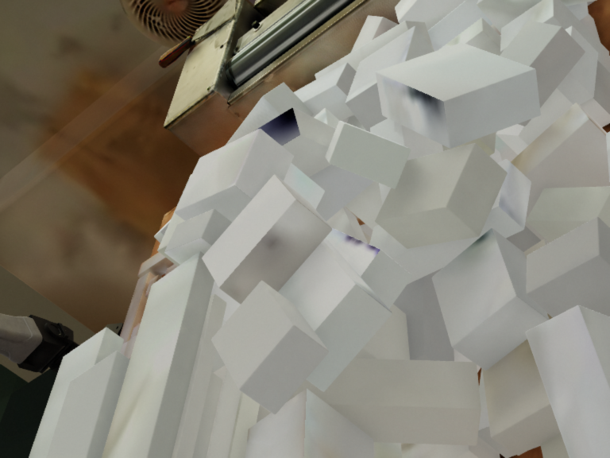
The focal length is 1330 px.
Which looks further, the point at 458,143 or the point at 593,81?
the point at 593,81

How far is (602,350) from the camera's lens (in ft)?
3.651

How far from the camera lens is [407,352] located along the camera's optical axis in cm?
141.1

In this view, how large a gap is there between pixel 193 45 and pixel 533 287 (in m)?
1.434

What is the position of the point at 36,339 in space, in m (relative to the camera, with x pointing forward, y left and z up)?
(2.188, 0.440, -0.182)

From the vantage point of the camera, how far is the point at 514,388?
4.107ft

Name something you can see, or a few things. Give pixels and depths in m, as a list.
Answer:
- loose foam block [246, 246]: 1.303 m
- stacked foam bar [136, 419]: 1.250 m

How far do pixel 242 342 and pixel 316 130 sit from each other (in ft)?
1.194

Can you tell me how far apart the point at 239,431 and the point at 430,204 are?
29.5 centimetres

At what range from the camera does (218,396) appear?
4.282ft

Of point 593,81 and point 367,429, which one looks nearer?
point 367,429

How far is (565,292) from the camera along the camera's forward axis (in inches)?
47.56

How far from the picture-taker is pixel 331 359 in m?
1.230

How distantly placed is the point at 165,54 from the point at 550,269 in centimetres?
146.9

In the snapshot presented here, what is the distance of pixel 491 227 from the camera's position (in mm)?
1373

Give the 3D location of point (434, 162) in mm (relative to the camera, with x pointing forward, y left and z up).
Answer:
(1391, -135, 69)

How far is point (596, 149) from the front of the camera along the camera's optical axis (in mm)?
1457
